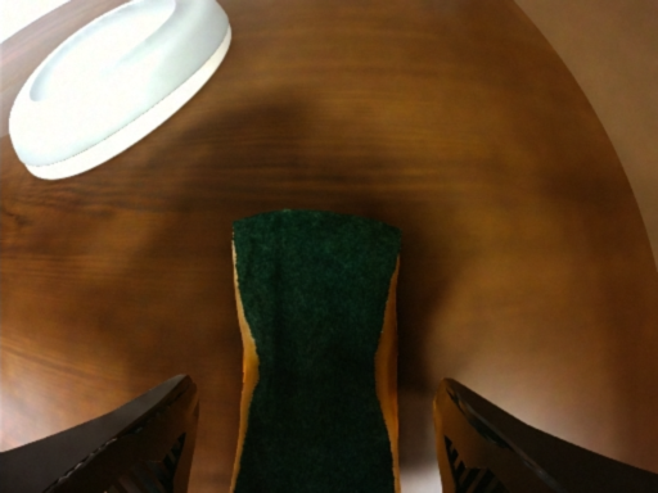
Answer this for the image: pixel column 300, row 492 closer to the camera than pixel column 392, row 387? Answer: Yes.
Answer this for the image: the light blue white plate at column 144, row 35 closer to the camera than pixel column 127, row 425? Answer: No.
Answer this for the image: pixel column 204, row 270 closer to the camera than pixel column 410, row 120? Answer: Yes.
Measure the straight-line distance from the light blue white plate at column 144, row 35 to pixel column 410, row 120. No need to be exact. Answer: ~0.16 m
Is the separation between pixel column 586, row 276 and the camera under 0.2 m? Answer: Yes.
i need the depth for pixel column 609, row 313
No need to be exact. Answer: Its depth is about 0.11 m.
Distance from pixel column 204, row 270 to pixel column 586, row 276? No need to be exact. Answer: 0.17 m or so.
Determine the distance from pixel column 392, row 387 to pixel column 609, row 313. No need to be exact. Answer: Close to 0.12 m.
